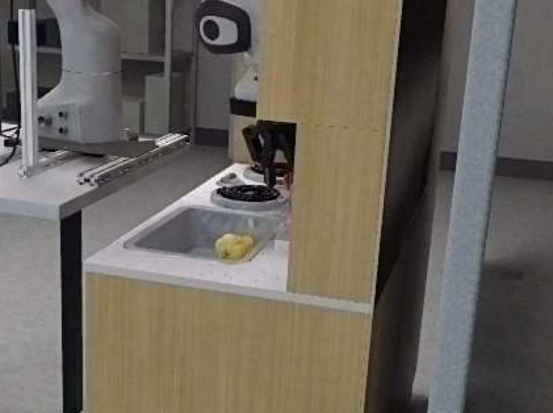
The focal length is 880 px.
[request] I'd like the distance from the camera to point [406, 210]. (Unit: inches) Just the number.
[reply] 53.1
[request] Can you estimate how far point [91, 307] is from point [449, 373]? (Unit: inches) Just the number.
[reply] 19.0
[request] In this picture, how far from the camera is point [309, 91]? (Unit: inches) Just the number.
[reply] 40.7
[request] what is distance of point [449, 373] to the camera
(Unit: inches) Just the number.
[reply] 38.9
